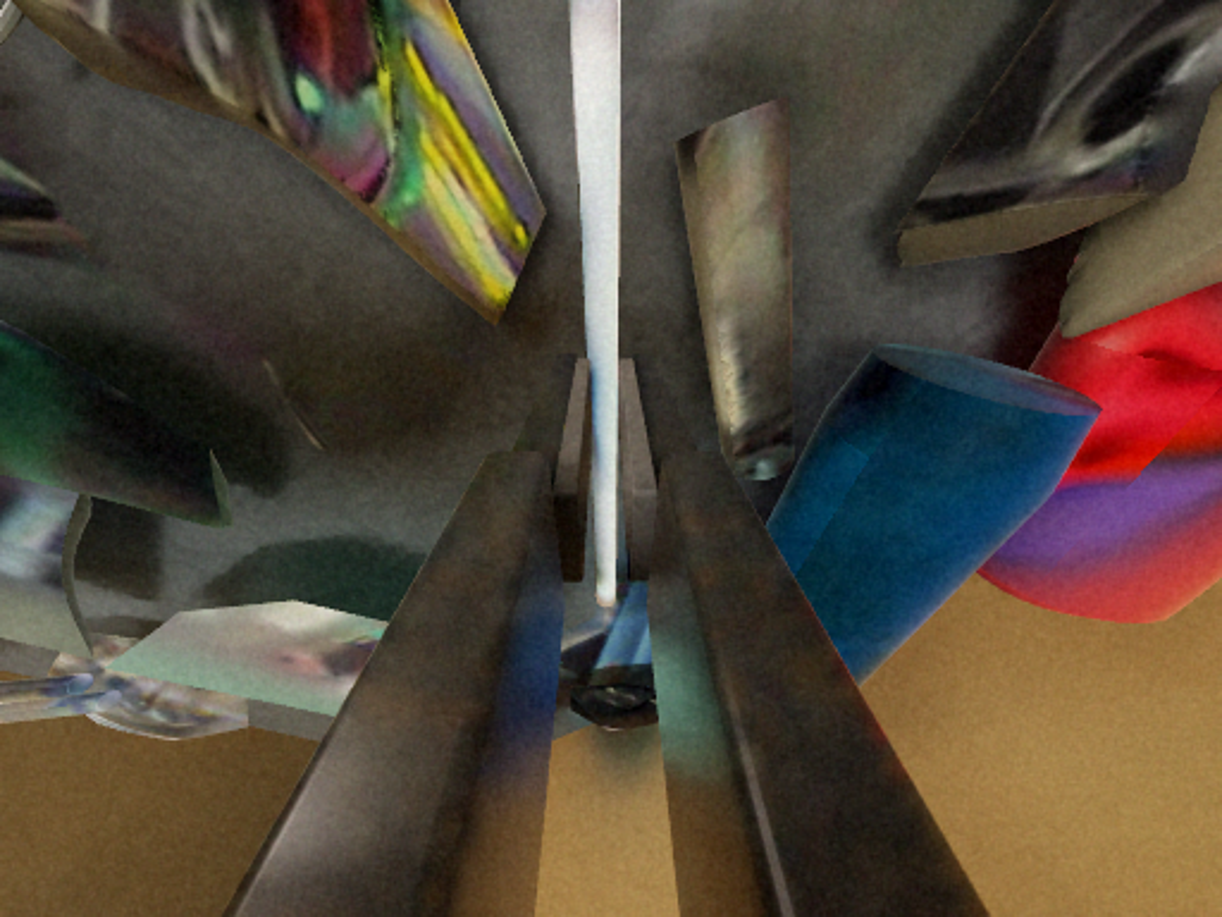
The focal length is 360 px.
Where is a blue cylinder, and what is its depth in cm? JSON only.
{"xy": [915, 435], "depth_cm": 12.6}
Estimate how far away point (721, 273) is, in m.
0.12
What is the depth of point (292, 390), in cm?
19.3
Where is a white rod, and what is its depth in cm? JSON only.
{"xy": [602, 232], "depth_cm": 7.1}
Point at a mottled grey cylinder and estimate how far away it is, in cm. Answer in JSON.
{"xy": [753, 213], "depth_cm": 11.2}
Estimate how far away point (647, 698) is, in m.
0.34
